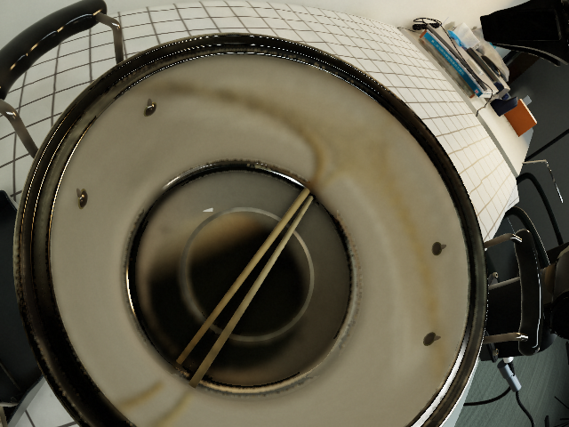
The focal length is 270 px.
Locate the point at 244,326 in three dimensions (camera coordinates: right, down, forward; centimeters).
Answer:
(-3.0, 8.5, 18.7)

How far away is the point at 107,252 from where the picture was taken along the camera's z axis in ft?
0.444

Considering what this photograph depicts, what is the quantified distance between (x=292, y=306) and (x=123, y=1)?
0.482 metres

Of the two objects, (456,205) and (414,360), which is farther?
(456,205)

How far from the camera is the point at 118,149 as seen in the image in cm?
11.8

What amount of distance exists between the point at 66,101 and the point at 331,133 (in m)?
0.276

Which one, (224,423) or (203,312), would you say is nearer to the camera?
(224,423)

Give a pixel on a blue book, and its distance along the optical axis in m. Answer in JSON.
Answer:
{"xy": [434, 44], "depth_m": 0.629}

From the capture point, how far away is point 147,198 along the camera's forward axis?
19.1cm

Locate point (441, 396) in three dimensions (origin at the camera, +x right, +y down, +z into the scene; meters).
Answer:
(0.074, 0.086, 0.089)

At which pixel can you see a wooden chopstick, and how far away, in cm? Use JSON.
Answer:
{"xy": [300, 197], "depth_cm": 24.0}

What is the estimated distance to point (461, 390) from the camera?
86 millimetres

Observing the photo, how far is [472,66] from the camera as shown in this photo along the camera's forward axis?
607 mm

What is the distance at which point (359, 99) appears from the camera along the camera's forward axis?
0.163m

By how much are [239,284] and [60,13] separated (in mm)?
201

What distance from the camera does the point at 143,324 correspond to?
0.161 metres

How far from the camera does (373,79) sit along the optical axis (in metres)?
0.155
